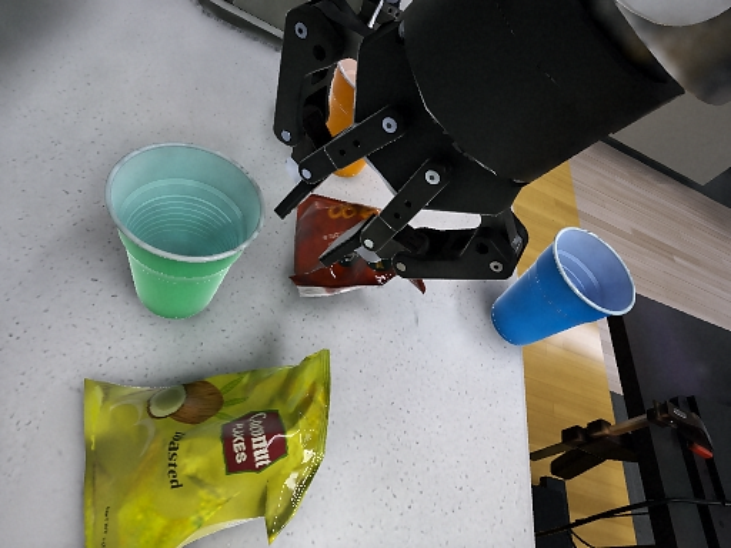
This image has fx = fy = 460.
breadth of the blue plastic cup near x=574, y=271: 7.8 cm
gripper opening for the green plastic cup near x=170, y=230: 8.9 cm
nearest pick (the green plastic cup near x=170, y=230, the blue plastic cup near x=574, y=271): the green plastic cup
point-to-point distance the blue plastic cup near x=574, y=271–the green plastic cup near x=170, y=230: 38.5 cm
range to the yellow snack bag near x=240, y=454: 26.6 cm
